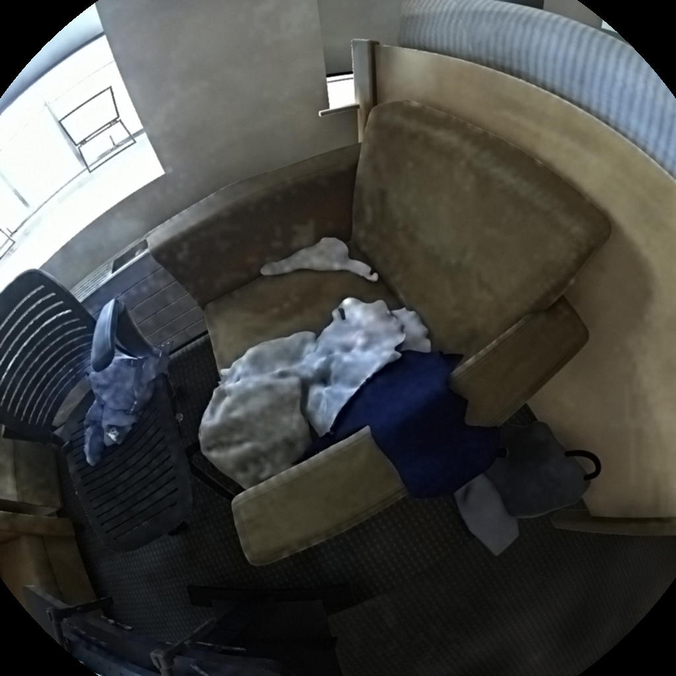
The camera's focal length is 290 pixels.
[INFO] straight-line distance point (100, 495) to the white cloth at (325, 258): 0.932 m
[INFO] the white shirt at (354, 354) observed depth: 0.528 m
[INFO] closer: the dark blue cloth at (434, 469) or the black chair at (155, 468): the dark blue cloth
[INFO] more distant of point (608, 391) / point (375, 653): point (375, 653)
